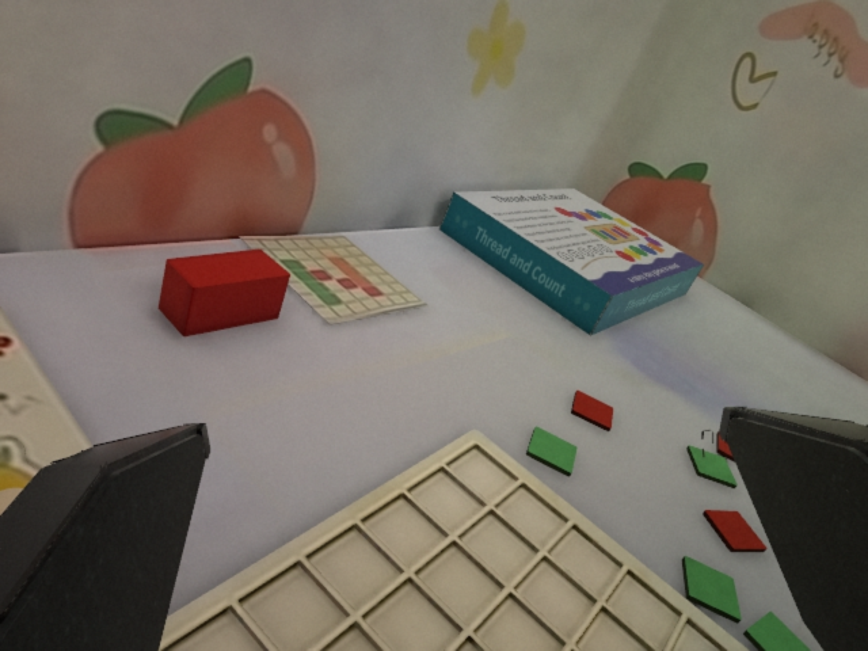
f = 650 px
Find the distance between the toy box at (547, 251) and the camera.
Relative to the camera, the toy box sits at a depth of 19.7 inches.
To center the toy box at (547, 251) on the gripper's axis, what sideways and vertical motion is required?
The sideways and vertical offset from the gripper's axis to the toy box at (547, 251) is 3.8 inches to the right and 3.5 inches down.
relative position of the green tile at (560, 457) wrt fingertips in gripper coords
I can touch the green tile at (560, 457) with my fingertips by moving 2.7 inches to the right, 5.5 inches down and 7.5 inches forward.
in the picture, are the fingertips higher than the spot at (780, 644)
Yes.
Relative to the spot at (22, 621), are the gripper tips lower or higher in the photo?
In the photo, the gripper tips appear higher than the spot at (22, 621).
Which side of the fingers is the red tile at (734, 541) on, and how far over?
To line the gripper up with the red tile at (734, 541), it needs to move 6.0 inches to the right.
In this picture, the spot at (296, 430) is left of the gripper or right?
Relative to my fingers, the spot at (296, 430) is on my left.
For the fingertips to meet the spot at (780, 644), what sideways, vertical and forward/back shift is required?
To touch the spot at (780, 644), the robot must shift its gripper 5.8 inches to the right, 7.1 inches down and 4.2 inches forward.
